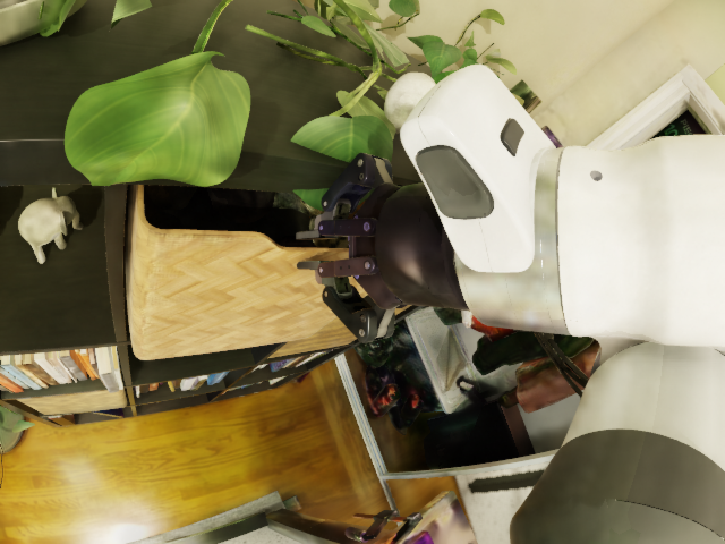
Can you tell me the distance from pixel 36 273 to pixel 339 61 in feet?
1.70

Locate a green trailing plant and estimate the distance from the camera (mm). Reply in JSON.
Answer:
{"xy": [169, 127], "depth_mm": 118}

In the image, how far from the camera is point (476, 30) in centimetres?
58.1

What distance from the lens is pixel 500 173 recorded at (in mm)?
109

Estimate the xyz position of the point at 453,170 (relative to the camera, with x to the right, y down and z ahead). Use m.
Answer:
(0.031, -0.035, 0.111)

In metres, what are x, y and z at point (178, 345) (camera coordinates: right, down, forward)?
(-0.238, 0.094, 0.391)

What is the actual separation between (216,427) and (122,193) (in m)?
1.47

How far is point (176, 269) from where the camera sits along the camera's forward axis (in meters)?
0.23

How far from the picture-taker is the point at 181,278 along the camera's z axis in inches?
9.75

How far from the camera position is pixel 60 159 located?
0.434ft

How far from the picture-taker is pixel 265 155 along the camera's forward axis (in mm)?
210

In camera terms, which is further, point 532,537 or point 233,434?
point 233,434

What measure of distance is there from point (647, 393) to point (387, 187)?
182 mm

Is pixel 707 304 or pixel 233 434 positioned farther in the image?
pixel 233 434

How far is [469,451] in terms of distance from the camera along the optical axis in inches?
70.19

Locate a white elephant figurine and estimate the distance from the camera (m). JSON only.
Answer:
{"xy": [40, 231], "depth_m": 0.322}

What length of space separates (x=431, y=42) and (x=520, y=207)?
0.38 m

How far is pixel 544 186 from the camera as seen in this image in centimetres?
11.3
